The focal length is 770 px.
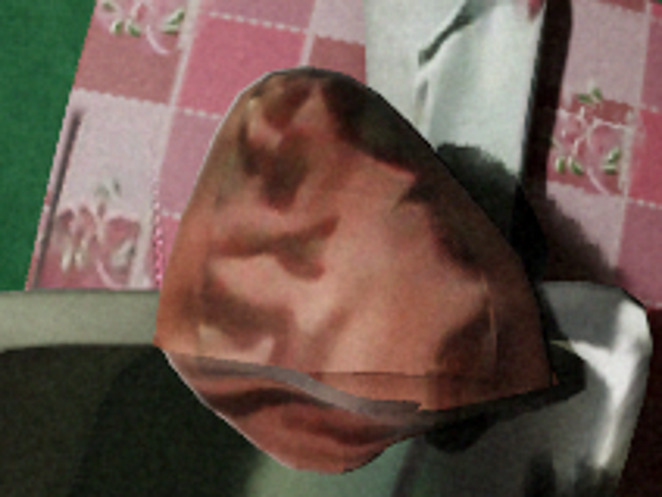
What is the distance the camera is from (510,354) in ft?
0.79

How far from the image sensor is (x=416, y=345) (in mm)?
233

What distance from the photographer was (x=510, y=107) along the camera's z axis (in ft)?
1.55

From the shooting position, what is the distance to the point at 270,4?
538 millimetres

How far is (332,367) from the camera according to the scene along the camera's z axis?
0.23 metres

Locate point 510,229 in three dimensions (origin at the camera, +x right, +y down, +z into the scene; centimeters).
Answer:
(11.6, -1.1, 48.7)

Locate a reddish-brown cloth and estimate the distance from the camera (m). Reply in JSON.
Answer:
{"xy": [413, 311], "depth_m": 0.236}

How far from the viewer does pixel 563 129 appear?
21.48 inches

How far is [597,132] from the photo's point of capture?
54.7 centimetres

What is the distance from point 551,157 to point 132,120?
305 millimetres

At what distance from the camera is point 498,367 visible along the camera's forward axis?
24.0cm

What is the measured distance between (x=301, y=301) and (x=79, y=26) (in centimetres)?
117.0

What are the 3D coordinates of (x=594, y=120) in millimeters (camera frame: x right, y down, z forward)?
(199, -95, 548)
